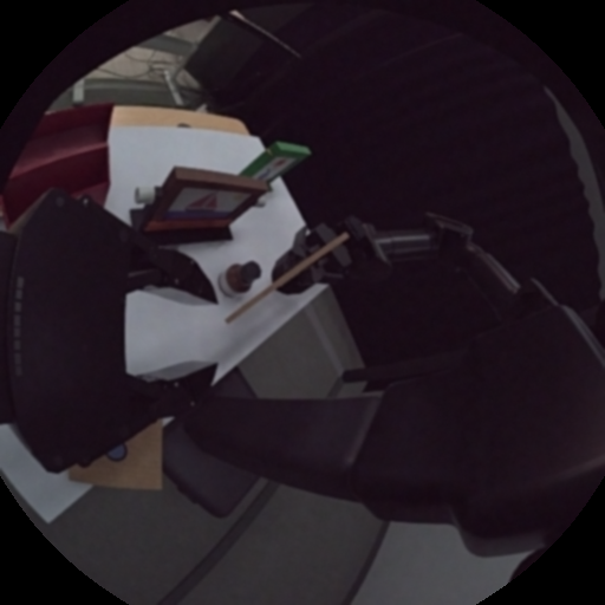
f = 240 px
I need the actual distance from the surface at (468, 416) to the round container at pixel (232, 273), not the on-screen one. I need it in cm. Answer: 39.1 centimeters
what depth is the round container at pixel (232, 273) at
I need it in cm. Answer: 37.2 centimeters
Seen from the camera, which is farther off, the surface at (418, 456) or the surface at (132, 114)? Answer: The surface at (132, 114)
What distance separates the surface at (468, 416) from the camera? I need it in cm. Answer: 21.4 centimeters
